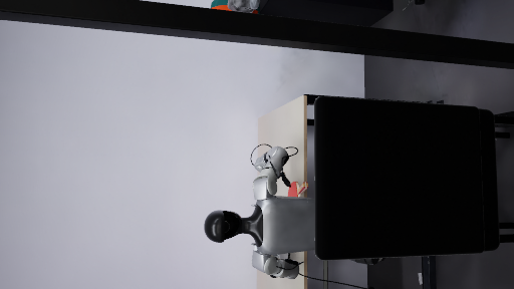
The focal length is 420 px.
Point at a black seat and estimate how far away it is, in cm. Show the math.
Location: (445, 194)
Opposite edges: (414, 102), (414, 256)
Apparent size = 256 - 102 = 154 px
Actual size ≈ 43.2 cm
Depth = focal length · actual size / apparent size = 420 · 43.2 / 154 = 117.8 cm
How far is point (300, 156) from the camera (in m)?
1.926
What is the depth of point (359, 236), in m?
1.112
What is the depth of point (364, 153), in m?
1.137
